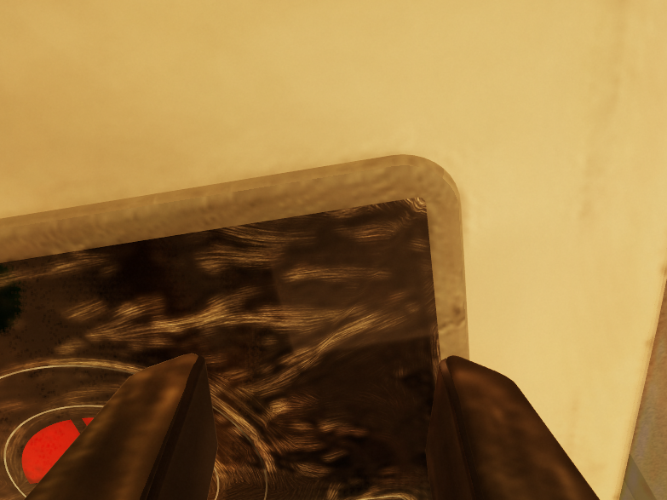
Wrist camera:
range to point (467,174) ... 102 millimeters
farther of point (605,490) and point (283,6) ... Point (605,490)
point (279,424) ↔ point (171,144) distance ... 78 millimeters
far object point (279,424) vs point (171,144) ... Point (279,424)
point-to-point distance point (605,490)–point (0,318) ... 177 millimeters
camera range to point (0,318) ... 116 millimeters
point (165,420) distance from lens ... 67 millimeters
